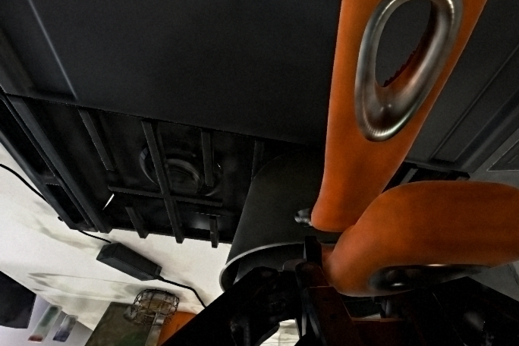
Work out how far left or right the cast iron grate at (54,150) is from the claw. Measure in mm. Tell me briefly. -> Looks like 302 mm to the left.
How far forward of the tool tip is the cast iron grate, along the tool axis, in mm? Tell me briefly. -> Approximately 172 mm.
Check the wrist cam and decide if the hand goes up or down to aim at the cast iron grate. Answer in a sentence. -> Go up.
